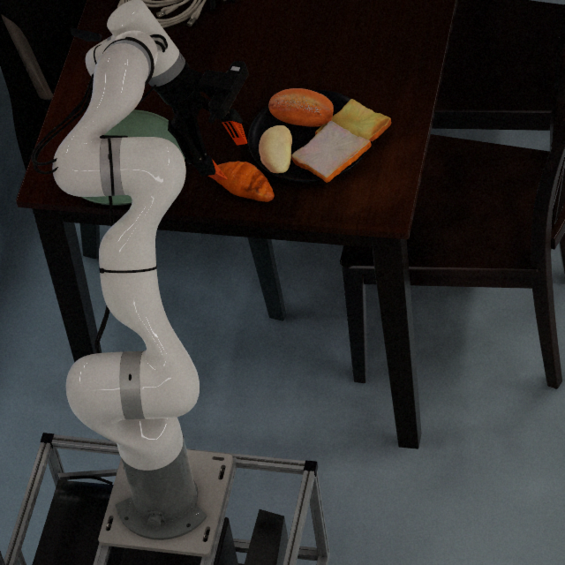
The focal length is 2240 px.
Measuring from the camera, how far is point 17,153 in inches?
223.17

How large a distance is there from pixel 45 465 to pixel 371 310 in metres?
1.141

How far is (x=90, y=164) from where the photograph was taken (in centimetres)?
385.7

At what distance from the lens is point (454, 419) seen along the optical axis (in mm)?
5004

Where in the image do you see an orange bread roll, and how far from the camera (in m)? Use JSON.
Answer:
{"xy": [305, 112], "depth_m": 4.529}

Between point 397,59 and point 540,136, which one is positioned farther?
point 540,136

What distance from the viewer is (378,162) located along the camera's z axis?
4.497m

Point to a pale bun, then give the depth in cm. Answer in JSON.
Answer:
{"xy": [270, 145], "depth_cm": 446.8}

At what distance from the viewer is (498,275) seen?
15.571 feet

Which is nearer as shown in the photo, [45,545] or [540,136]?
[45,545]

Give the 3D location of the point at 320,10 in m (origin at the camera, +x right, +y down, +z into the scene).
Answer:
(0.082, -0.583, 4.798)

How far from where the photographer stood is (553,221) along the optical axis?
480.3 cm

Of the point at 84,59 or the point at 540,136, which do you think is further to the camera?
the point at 540,136

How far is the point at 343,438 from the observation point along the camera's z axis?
5001mm

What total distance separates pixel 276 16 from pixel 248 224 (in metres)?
0.581

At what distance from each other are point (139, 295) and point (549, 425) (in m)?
1.397

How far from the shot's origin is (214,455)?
429.6 centimetres

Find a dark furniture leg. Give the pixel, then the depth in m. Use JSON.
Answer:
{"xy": [265, 277], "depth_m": 5.128}

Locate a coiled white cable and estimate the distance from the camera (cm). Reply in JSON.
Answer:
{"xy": [194, 10], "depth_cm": 482.5}

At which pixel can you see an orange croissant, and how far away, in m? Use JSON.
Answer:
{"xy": [255, 187], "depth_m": 4.440}

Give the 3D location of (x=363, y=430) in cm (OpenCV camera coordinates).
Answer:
(18.1, 33.1, 501.0)

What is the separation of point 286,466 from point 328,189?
575 mm
